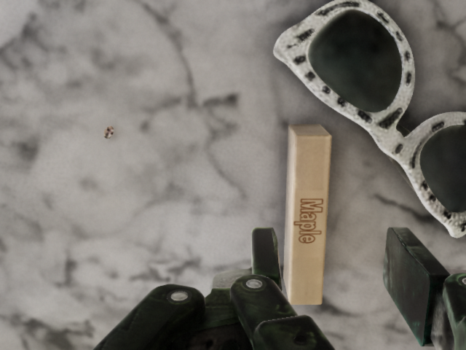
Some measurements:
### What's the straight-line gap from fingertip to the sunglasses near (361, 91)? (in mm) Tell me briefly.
About 66 mm straight-line.

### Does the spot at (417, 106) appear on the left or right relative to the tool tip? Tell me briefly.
Right for the spot at (417, 106).

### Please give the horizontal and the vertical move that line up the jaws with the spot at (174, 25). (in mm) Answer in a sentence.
Move 56 mm to the left and 75 mm up.

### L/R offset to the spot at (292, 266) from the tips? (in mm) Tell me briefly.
Approximately 7 mm to the left.

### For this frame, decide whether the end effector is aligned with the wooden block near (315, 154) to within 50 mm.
yes

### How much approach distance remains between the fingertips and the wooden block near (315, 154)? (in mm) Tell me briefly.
33 mm along the approach axis.

